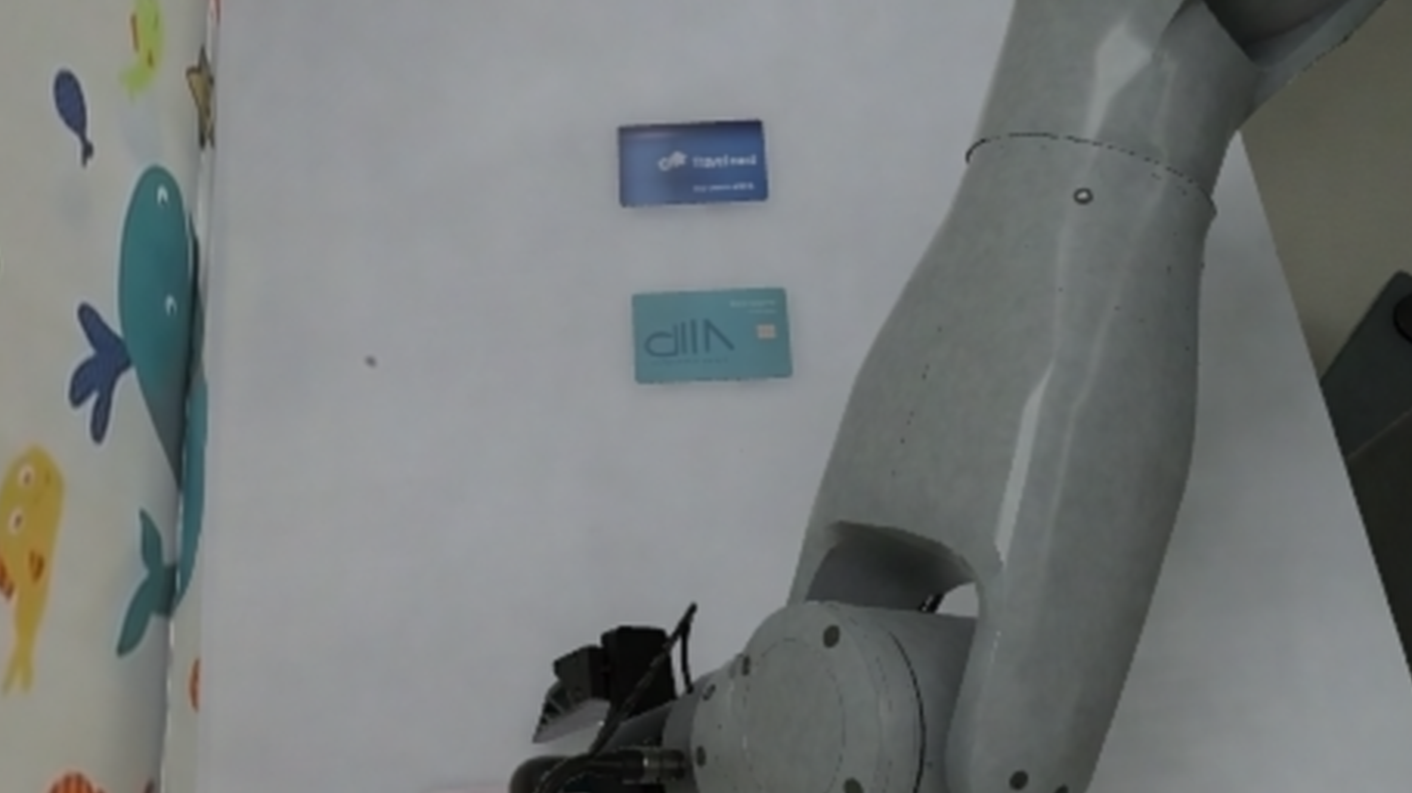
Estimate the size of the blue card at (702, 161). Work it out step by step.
Actual size: about 8.4 cm
Opposite edges: (619, 166), (764, 159)
Apparent size = sqrt((764 - 619)^2 + (166 - 159)^2) = 145 px
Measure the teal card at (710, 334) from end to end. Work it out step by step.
Actual size: about 8.5 cm
Opposite edges: (634, 338), (789, 331)
Apparent size = sqrt((789 - 634)^2 + (338 - 331)^2) = 155 px
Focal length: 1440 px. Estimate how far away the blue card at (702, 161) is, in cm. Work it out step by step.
Distance from the camera = focal length * actual size / apparent size = 1440 * 8.4 / 145 = 83.4 cm
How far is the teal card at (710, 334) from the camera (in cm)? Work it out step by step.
Distance from the camera = focal length * actual size / apparent size = 1440 * 8.5 / 155 = 79.0 cm
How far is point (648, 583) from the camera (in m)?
0.74
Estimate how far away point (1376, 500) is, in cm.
79.6
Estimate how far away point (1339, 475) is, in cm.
73.8
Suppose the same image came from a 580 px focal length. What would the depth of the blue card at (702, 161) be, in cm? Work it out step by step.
Distance from the camera = focal length * actual size / apparent size = 580 * 8.4 / 145 = 33.6 cm
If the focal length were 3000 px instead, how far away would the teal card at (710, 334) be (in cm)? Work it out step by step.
Distance from the camera = focal length * actual size / apparent size = 3000 * 8.5 / 155 = 164.5 cm
